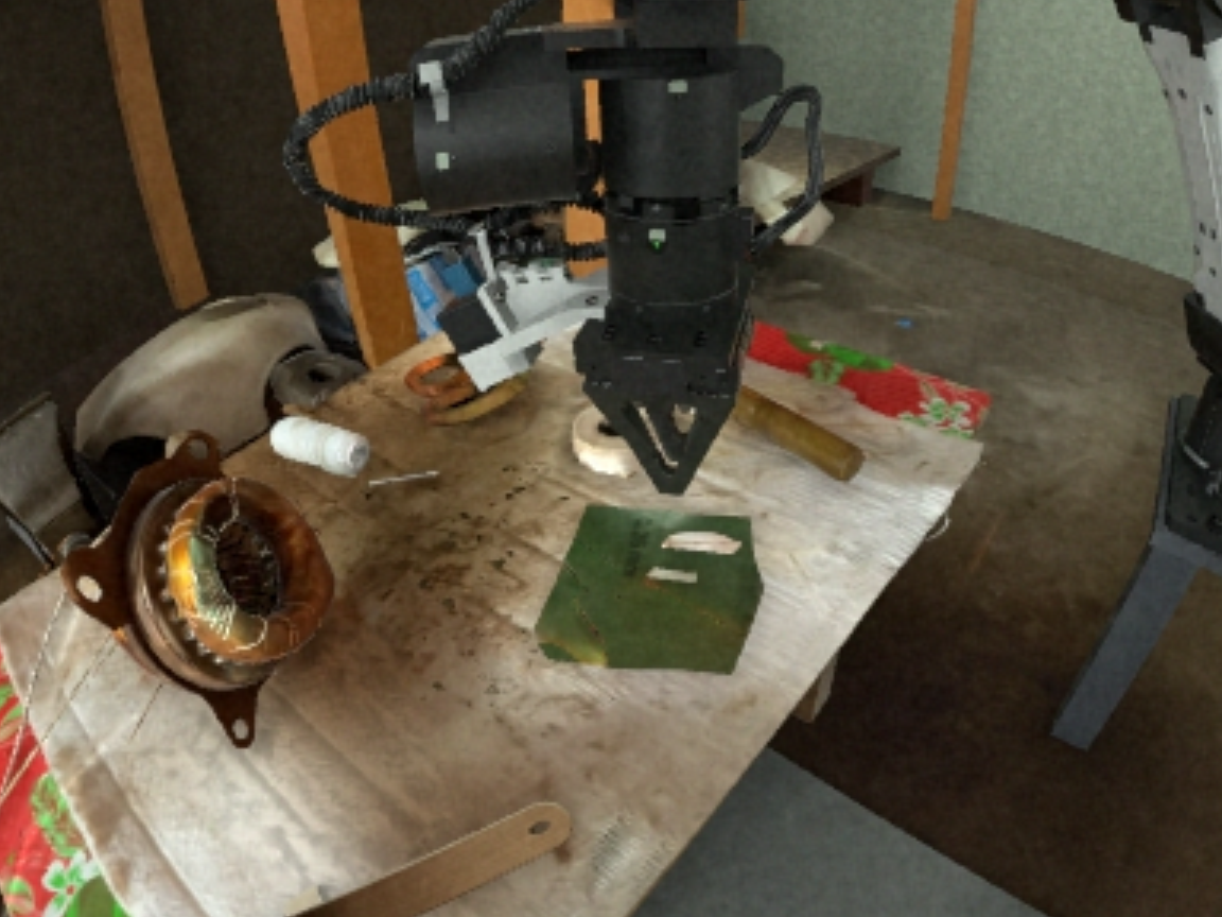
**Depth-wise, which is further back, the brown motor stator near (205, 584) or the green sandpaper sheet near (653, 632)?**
the green sandpaper sheet

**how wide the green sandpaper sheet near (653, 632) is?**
about 0.105 m

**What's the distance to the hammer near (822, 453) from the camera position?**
about 0.456 m

